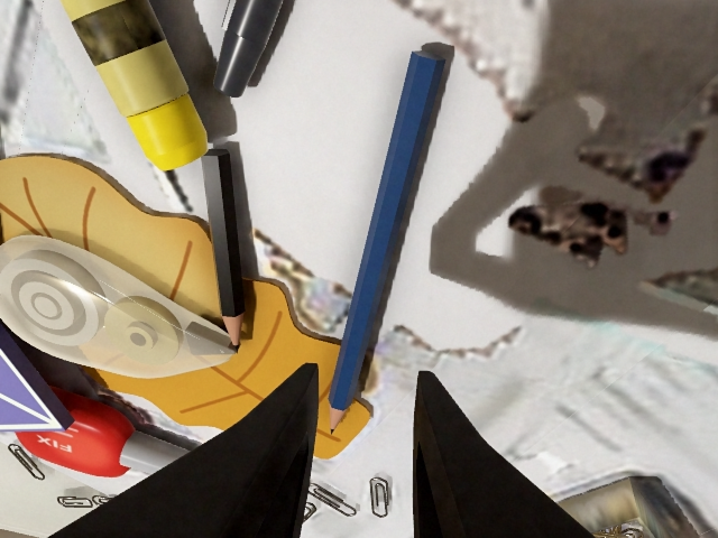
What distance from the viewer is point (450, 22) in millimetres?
121

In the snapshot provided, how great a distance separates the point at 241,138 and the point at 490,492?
0.109 meters

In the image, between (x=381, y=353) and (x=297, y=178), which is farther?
(x=381, y=353)

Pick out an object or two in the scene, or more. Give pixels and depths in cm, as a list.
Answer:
- blue pencil [356, 326]: 15.8 cm
- short black pencil [212, 169]: 14.2 cm
- translucent correction tape [99, 319]: 16.9 cm
- yellow glue stick [130, 54]: 12.0 cm

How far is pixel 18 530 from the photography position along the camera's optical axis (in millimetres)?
284

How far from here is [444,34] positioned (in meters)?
0.122

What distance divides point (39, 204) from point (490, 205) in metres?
0.131

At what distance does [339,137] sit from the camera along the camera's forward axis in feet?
0.457

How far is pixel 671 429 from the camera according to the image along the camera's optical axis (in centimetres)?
16.8

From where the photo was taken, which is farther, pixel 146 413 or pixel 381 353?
pixel 146 413

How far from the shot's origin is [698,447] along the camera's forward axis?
0.170 meters

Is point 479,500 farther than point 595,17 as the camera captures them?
No

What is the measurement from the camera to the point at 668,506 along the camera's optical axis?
0.185 m

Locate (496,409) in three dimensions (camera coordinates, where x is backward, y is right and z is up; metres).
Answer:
(-0.177, 0.044, -0.045)

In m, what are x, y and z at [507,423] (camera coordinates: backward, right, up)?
(-0.179, 0.048, -0.050)

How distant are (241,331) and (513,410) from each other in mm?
90

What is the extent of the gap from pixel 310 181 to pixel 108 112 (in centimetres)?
5.7

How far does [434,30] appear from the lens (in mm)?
122
